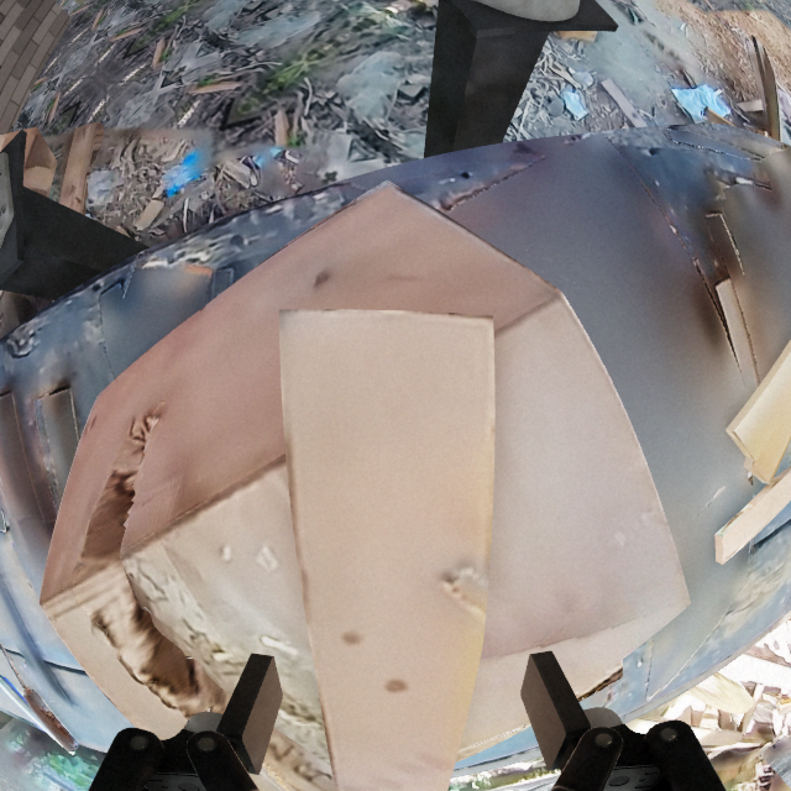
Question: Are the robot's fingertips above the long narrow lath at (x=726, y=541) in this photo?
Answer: no

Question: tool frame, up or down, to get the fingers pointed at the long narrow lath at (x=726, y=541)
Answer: down

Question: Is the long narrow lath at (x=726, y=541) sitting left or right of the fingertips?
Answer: right

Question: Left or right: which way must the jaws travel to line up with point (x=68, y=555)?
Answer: left

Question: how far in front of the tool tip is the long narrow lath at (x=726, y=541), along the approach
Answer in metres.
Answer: 0.159 metres

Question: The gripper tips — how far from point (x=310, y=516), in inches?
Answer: 2.6 inches

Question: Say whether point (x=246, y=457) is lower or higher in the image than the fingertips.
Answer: higher

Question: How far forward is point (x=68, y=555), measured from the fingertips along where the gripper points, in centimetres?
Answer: 3.5 centimetres

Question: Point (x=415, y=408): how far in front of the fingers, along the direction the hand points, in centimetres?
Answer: 0.6 centimetres

